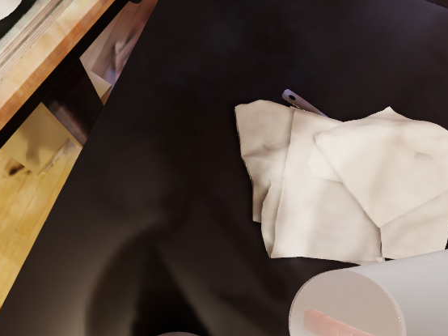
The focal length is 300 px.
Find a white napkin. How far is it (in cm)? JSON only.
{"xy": [369, 166], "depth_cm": 44.1}
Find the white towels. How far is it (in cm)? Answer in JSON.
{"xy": [329, 209], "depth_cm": 45.2}
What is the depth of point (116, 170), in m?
0.47
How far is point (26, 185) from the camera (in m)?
1.22
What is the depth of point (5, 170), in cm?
123.4
